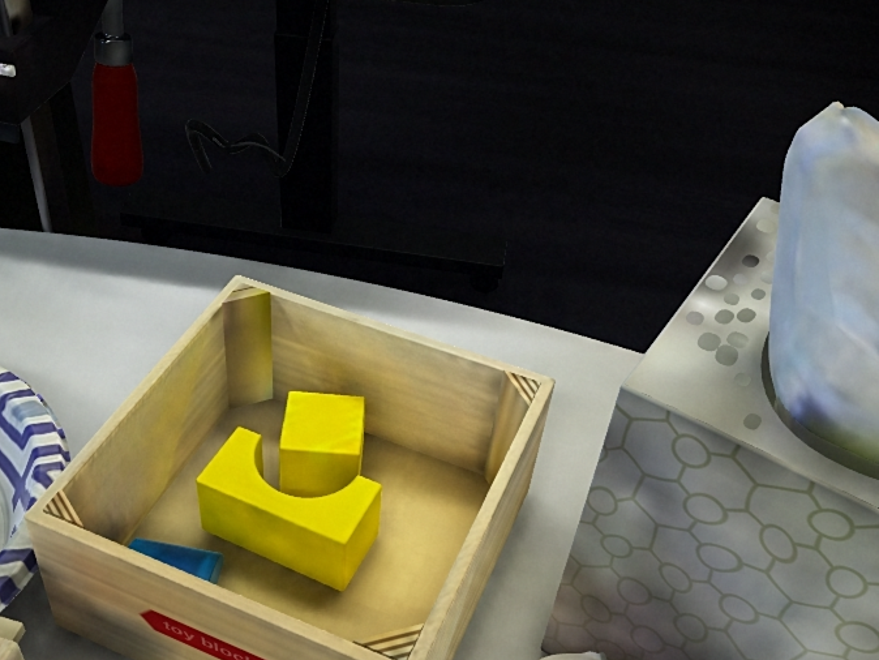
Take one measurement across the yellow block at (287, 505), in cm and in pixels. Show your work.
Physical span ≈ 6.7 cm
Opposite edges: (204, 468), (372, 543)
Span in pixels = √((372 − 204)² + (543 − 468)²) = 184 px
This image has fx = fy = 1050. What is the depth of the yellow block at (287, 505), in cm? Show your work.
Depth = focal length × physical span / span in pixels = 1050 × 6.7 / 184 = 38.2 cm
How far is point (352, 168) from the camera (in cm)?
189.6
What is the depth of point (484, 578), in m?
0.372
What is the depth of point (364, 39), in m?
2.248
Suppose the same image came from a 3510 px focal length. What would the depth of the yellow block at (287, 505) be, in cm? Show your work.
Depth = focal length × physical span / span in pixels = 3510 × 6.7 / 184 = 127.8 cm
